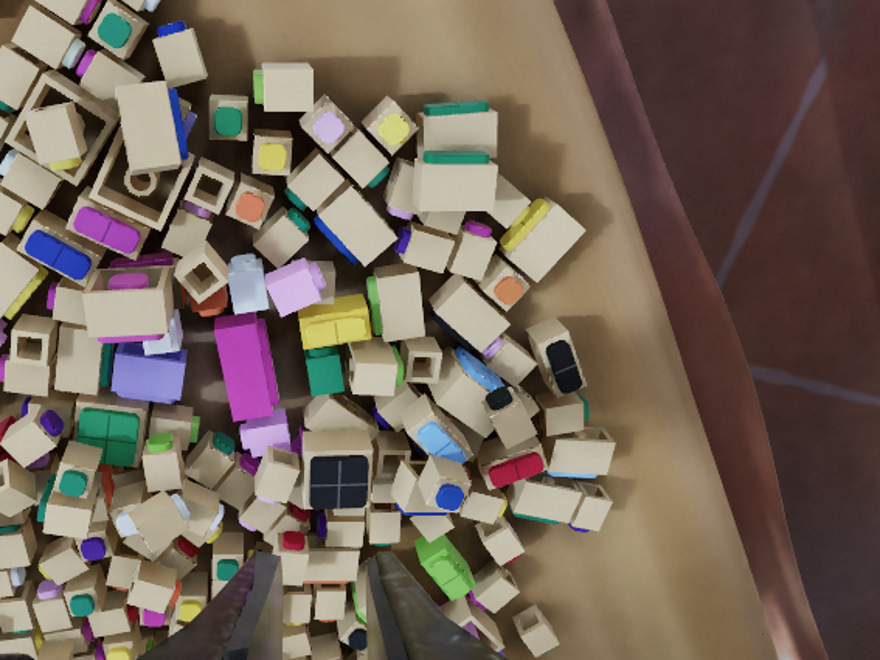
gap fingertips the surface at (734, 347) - 14.7 centimeters.
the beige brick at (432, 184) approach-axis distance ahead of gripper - 6.4 centimeters.
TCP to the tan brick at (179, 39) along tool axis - 7.6 centimeters.
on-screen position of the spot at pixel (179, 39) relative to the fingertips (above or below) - Above.
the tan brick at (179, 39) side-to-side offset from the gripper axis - Left 2.7 centimeters.
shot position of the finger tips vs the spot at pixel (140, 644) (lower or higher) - Higher.
